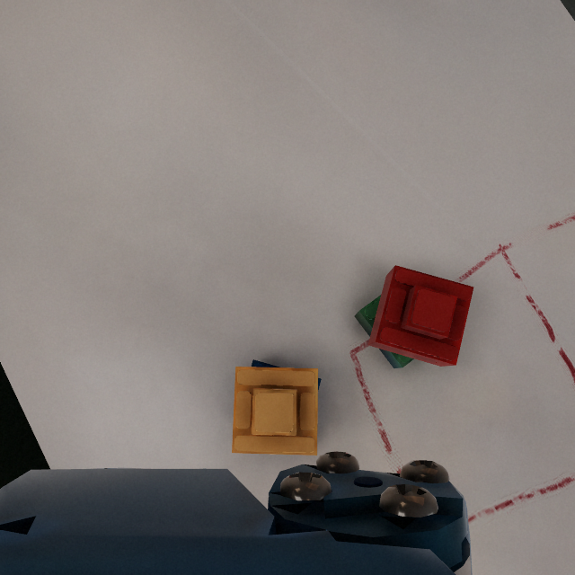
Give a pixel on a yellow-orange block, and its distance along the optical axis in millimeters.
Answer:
(265, 422), 165 millimeters

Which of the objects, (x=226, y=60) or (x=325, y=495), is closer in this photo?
(x=325, y=495)

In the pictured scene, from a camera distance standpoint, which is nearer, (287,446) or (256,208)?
(287,446)

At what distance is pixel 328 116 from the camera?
10.00 inches

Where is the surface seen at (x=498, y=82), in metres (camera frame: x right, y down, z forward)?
(0.115, -0.112, 0.256)

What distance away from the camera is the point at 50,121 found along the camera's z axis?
0.842 ft

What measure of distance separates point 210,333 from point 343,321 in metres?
0.067

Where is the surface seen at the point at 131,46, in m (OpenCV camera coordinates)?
(-0.088, -0.137, 0.265)

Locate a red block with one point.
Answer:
[409,327]

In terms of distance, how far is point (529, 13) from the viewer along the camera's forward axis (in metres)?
0.264

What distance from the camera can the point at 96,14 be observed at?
269mm

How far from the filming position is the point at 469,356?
22.8cm

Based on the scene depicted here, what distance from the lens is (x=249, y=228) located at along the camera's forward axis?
24.3 cm

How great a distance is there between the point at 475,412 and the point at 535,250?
3.46 inches

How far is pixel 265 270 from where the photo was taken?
0.238 m

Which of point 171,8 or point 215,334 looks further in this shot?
point 171,8

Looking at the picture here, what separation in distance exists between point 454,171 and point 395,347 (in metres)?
0.117

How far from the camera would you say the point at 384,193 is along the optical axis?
0.245 meters

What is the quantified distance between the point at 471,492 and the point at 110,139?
25.5 centimetres
